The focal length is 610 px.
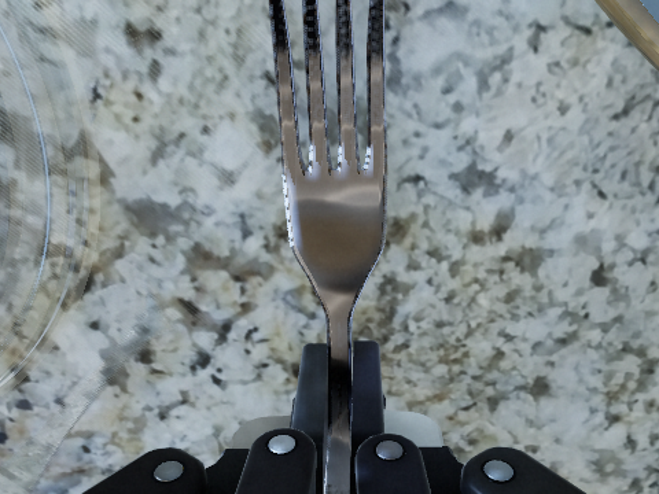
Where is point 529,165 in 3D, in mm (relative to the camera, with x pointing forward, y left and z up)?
(188, -63, 26)

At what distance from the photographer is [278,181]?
0.19m

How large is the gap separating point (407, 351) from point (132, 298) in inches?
3.79

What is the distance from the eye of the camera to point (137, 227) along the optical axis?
0.20 metres

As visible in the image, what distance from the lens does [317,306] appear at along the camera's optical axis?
207 millimetres

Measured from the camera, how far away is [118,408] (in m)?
0.23

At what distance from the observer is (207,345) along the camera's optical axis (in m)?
0.21

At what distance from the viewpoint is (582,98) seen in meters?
0.18

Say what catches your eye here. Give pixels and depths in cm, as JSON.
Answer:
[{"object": "silver fork", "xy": [334, 235], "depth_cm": 13.7}]

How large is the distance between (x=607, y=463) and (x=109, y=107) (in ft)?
0.71

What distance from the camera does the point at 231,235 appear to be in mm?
199

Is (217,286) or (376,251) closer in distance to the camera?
(376,251)

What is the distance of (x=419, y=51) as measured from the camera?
0.18m

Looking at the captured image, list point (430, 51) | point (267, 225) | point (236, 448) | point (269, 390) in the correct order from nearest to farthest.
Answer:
1. point (236, 448)
2. point (430, 51)
3. point (267, 225)
4. point (269, 390)

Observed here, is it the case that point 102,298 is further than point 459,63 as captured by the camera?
Yes

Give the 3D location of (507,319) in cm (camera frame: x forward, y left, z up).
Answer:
(20.7, -6.2, -2.5)

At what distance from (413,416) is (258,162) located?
0.323 feet

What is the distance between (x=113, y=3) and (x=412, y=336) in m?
0.14
